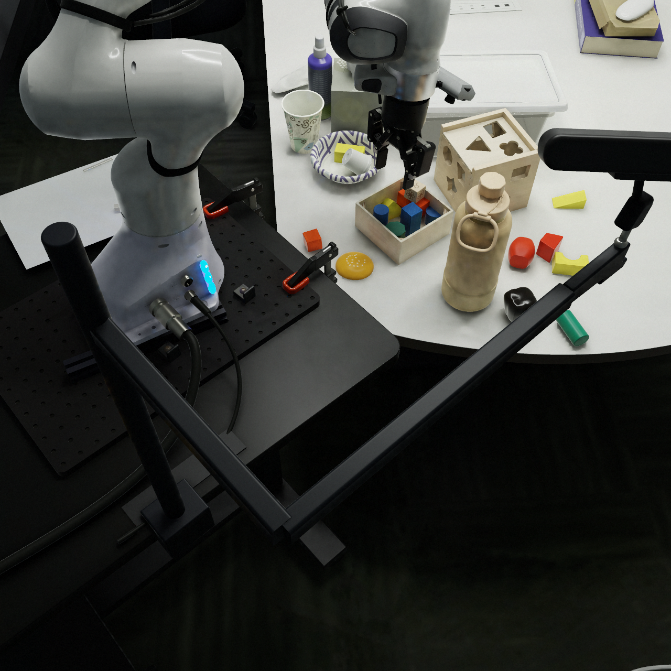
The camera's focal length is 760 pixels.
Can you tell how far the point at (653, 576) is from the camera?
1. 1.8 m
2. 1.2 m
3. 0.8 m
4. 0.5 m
1
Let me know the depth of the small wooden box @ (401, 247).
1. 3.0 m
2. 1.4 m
2
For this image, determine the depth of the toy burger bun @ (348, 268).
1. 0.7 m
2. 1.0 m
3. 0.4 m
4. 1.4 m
4
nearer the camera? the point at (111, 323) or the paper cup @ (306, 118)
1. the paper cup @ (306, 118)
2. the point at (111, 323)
2
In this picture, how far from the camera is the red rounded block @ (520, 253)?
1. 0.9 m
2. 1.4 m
2
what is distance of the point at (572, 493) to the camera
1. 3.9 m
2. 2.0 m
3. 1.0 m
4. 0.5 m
2
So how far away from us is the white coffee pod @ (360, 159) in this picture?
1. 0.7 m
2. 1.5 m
2
